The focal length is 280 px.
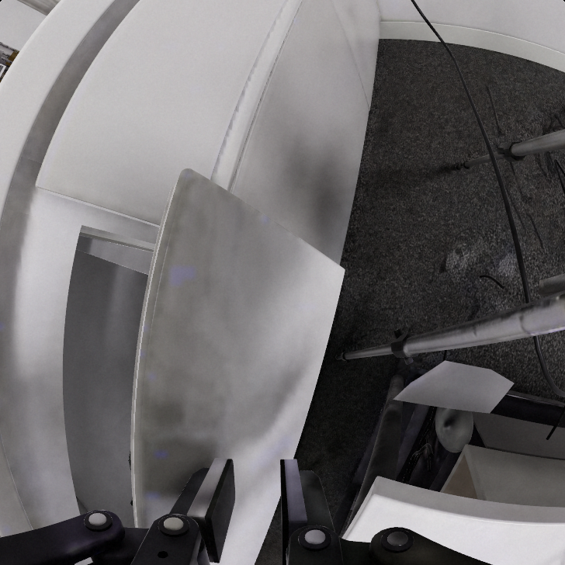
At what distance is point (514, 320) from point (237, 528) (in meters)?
0.231

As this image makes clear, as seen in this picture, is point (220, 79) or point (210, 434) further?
point (220, 79)

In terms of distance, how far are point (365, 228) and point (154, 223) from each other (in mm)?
769

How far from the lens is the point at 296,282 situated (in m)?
0.121

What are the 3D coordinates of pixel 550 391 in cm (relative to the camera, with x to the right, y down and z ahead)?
(85.8, 34.3, 53.6)

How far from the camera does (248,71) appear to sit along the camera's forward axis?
0.828 feet

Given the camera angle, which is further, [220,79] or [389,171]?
[389,171]

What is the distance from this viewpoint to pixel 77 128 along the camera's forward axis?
12.7cm

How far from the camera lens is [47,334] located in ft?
0.511

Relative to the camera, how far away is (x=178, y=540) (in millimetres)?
39

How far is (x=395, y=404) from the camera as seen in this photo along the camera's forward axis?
476 millimetres

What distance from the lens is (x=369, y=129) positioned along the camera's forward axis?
2.920 ft

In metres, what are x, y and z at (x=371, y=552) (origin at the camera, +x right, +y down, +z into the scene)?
(0.019, 0.058, 0.037)

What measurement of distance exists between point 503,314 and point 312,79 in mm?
455

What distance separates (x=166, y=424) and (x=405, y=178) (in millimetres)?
961

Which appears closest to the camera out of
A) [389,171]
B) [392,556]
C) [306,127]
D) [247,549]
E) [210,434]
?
[392,556]

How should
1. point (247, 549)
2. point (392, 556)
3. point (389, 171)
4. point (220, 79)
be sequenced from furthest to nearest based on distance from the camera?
point (389, 171) > point (220, 79) > point (247, 549) > point (392, 556)

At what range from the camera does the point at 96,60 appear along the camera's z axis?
0.116m

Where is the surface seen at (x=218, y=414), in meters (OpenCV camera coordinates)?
(-0.022, 0.045, 0.086)

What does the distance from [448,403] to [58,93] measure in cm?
51.0

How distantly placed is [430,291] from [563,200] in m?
0.626

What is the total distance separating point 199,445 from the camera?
7.8 centimetres

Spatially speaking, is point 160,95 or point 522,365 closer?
point 160,95
